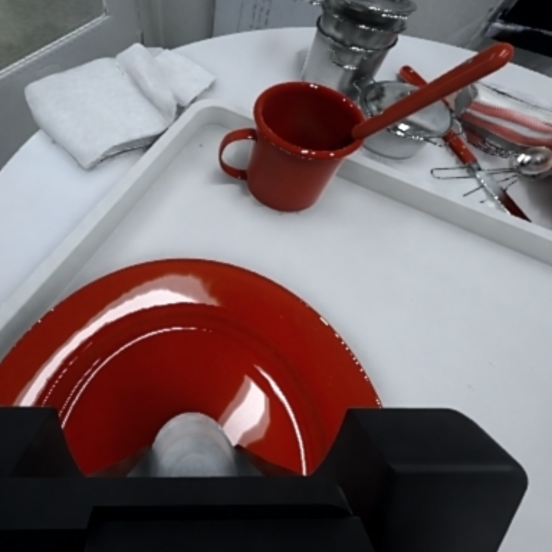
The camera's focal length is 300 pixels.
Say the depth of point (306, 78).
About 0.387 metres from the camera.
Give me the depth of the low steel pot located at (388, 141).
Close to 0.349 metres.
Quick one: depth of the white folded cloth located at (92, 120)?
That's 0.255 metres.
How far is the red handled knife located at (498, 193) from me, looking through this camera?
0.381 metres or so.
Checking: how far is the red mug located at (327, 114) from my camera right now?
About 0.273 metres from the camera.
For this image, determine the depth of point (76, 377).
Around 0.181 metres.
